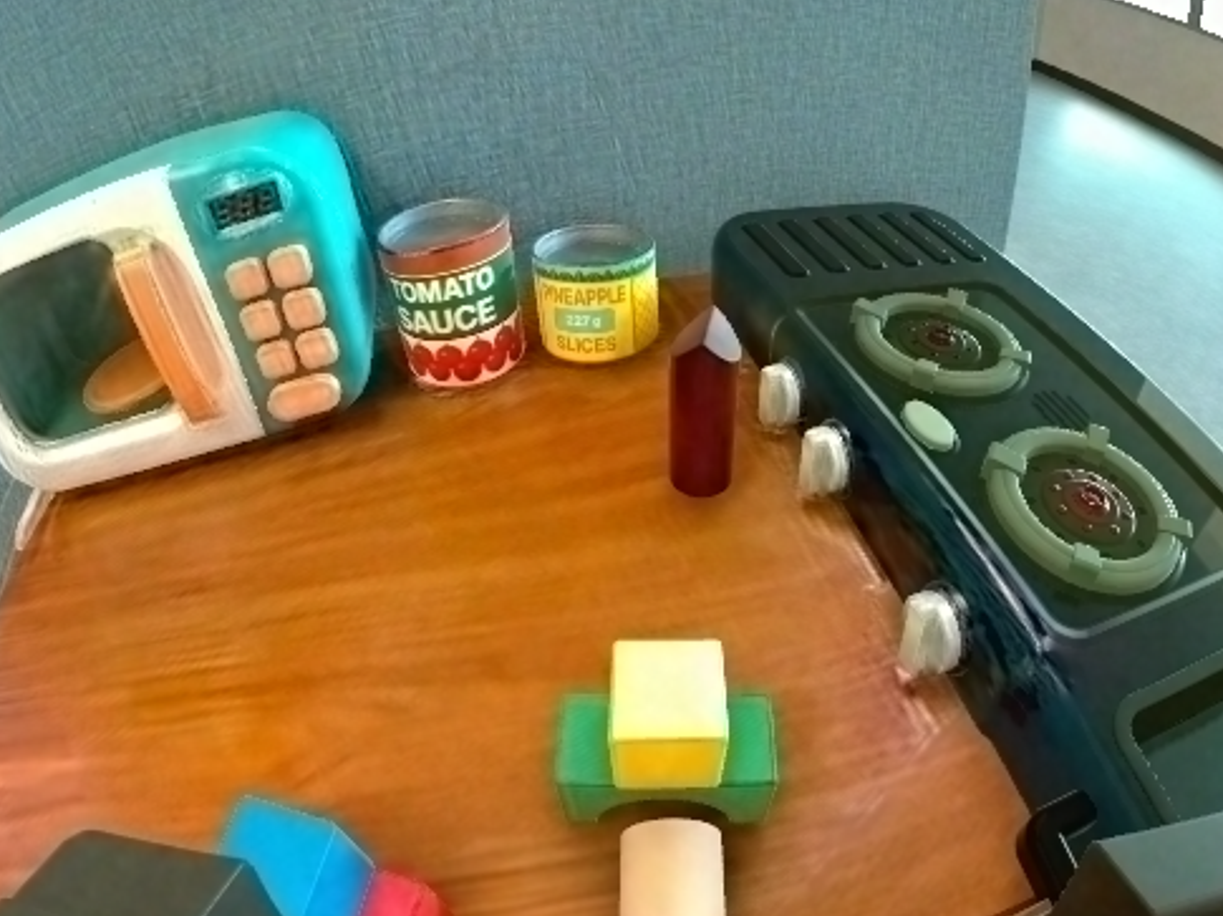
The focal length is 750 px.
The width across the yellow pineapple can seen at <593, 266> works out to 61 mm.
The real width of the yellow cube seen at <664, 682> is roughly 28 mm.
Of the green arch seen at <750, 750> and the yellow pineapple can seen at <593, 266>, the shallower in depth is the green arch.
